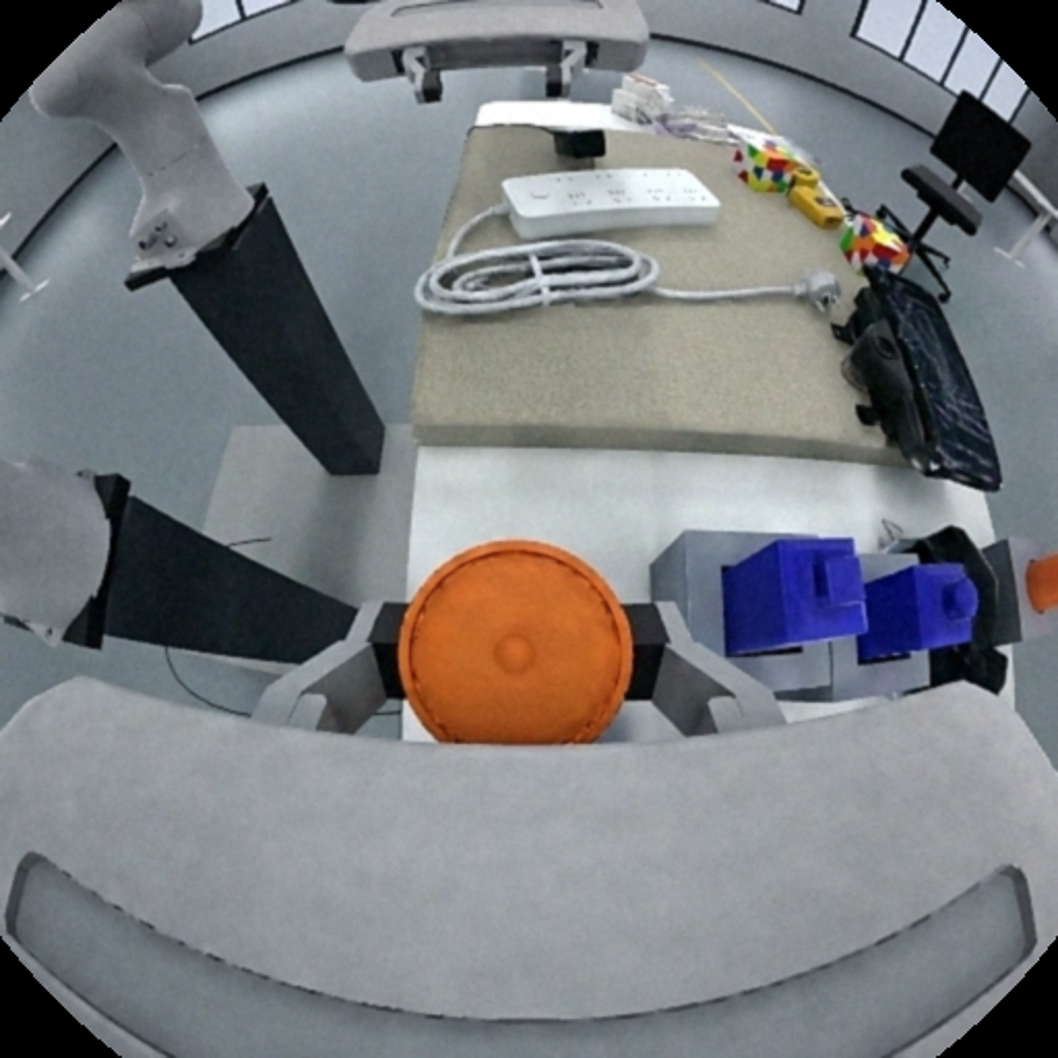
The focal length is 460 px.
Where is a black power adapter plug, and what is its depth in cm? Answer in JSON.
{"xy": [577, 145], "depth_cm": 38.3}
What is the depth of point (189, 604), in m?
0.425
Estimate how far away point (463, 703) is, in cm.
8.3
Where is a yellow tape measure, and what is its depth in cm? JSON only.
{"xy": [825, 215], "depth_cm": 38.4}
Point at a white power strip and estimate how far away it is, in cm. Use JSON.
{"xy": [527, 207], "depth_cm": 35.0}
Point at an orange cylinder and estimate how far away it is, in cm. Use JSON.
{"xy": [507, 618], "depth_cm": 8.8}
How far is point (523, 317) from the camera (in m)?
0.338
